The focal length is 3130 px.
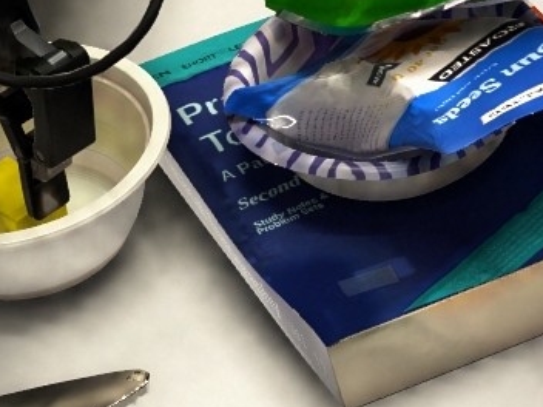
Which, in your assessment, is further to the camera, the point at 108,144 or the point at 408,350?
the point at 108,144

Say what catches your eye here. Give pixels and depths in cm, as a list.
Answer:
- blue snack bag (454, 96): 137.6 cm

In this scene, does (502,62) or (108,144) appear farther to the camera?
(108,144)

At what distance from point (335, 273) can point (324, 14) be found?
12.6 cm

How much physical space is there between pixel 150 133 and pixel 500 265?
193mm

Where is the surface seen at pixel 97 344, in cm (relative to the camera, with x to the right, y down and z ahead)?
(-8.0, 6.5, 144.0)

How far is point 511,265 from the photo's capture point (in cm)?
137.7

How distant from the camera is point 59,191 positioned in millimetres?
1460

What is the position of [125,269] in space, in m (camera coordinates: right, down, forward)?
(-0.069, 0.031, 1.480)

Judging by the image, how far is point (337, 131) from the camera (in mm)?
1411

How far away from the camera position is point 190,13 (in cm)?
163.7

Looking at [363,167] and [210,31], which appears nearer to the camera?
[363,167]

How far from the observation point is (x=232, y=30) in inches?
60.86

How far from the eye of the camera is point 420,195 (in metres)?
1.425

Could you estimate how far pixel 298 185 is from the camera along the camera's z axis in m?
1.444

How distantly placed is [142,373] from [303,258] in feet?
0.294

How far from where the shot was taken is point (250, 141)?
1.417 metres
